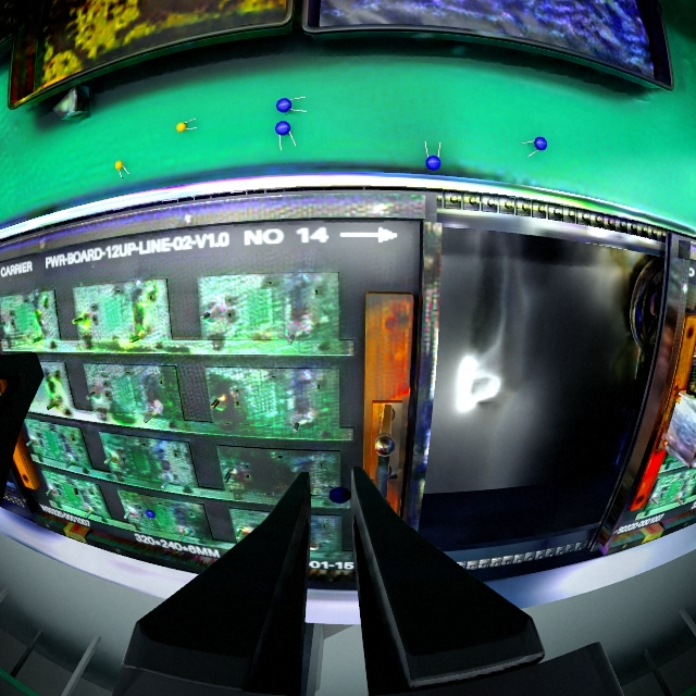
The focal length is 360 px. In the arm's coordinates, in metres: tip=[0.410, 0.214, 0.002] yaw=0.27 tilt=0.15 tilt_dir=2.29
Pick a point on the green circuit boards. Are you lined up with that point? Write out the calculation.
Green circuit boards: pixel (172, 521)
Going straight down, the gripper lands at: (339, 401)
Error right in the image ≈ -0.111 m
Error up in the image ≈ -0.094 m
Image right, in the arm's axes = (cos(yaw), sin(yaw)) = (cos(0.27), sin(0.27)) = (0.964, 0.267)
Image up, in the arm's axes = (-sin(yaw), cos(yaw)) = (-0.267, 0.964)
Move = error right × image right + error up × image up = -0.111 × (0.964, 0.267) + (-0.094) × (-0.267, 0.964) = (-0.082, -0.120) m
New position = tip + move = (0.410, 0.214) + (-0.082, -0.120) = (0.328, 0.094) m
Distance to move = √((-0.082)² + (-0.120)²) = 0.145 m
Lined up (within 0.02 m)? 0.145 ≥ 0.02, so no
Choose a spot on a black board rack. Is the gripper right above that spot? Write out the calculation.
Black board rack: pixel (294, 226)
Going straight down, the gripper lands at: (339, 401)
Error right in the image ≈ -0.022 m
Error up in the image ≈ 0.083 m
Image right, in the arm's axes = (cos(yaw), sin(yaw)) = (cos(0.27), sin(0.27)) = (0.964, 0.267)
Image up, in the arm's axes = (-sin(yaw), cos(yaw)) = (-0.267, 0.964)
Move = error right × image right + error up × image up = -0.022 × (0.964, 0.267) + 0.083 × (-0.267, 0.964) = (-0.043, 0.074) m
New position = tip + move = (0.410, 0.214) + (-0.043, 0.074) = (0.367, 0.288) m
Distance to move = √((-0.043)² + 0.074²) = 0.086 m
Lined up (within 0.02 m)? 0.086 ≥ 0.02, so no
